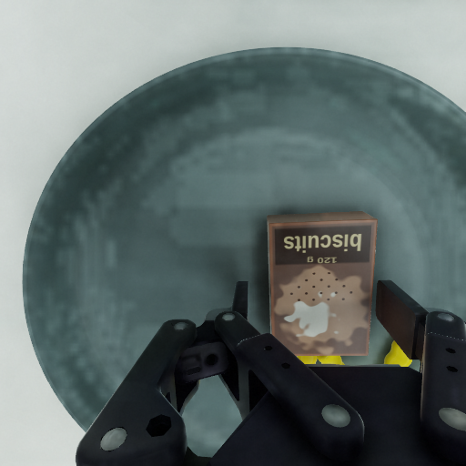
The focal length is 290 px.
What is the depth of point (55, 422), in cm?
22.0
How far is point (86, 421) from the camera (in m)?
0.17
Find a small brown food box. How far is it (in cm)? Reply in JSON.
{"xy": [303, 308], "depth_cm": 15.3}
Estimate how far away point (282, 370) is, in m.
0.08
